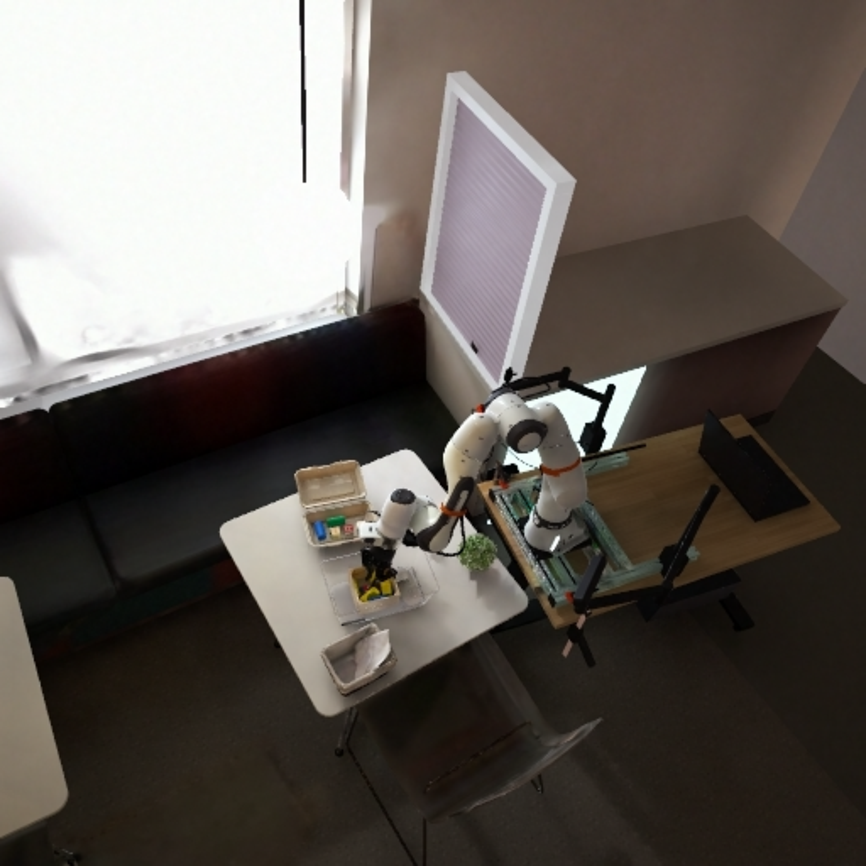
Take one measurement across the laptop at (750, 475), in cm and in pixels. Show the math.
Actual size ≈ 43.3 cm
Edge pixels: (704, 422), (783, 512)
Size in the image = √((783 − 704)² + (512 − 422)²) = 120 px
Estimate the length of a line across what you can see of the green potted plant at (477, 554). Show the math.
Actual size ≈ 11.9 cm
Edge pixels: (471, 569), (485, 536)
Size in the image = √((485 − 471)² + (569 − 536)²) = 36 px
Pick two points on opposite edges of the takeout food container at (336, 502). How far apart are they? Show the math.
Actual size ≈ 20.2 cm
Edge pixels: (306, 509), (365, 497)
Size in the image = √((365 − 306)² + (509 − 497)²) = 60 px
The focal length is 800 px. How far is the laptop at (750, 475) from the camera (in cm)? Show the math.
Depth = focal length × actual size ÷ size in the image = 800 × 43.3 ÷ 120 = 288.7 cm
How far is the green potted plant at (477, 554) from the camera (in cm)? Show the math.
Depth = focal length × actual size ÷ size in the image = 800 × 11.9 ÷ 36 = 264.4 cm
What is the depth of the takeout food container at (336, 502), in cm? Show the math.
Depth = focal length × actual size ÷ size in the image = 800 × 20.2 ÷ 60 = 269.3 cm
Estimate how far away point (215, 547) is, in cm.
290.4
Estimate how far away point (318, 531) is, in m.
2.64
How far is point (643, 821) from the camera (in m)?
2.87
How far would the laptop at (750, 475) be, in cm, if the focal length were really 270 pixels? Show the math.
Depth = focal length × actual size ÷ size in the image = 270 × 43.3 ÷ 120 = 97.4 cm
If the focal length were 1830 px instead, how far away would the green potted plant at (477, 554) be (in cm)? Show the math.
Depth = focal length × actual size ÷ size in the image = 1830 × 11.9 ÷ 36 = 604.9 cm
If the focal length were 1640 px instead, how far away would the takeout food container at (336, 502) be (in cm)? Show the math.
Depth = focal length × actual size ÷ size in the image = 1640 × 20.2 ÷ 60 = 552.1 cm
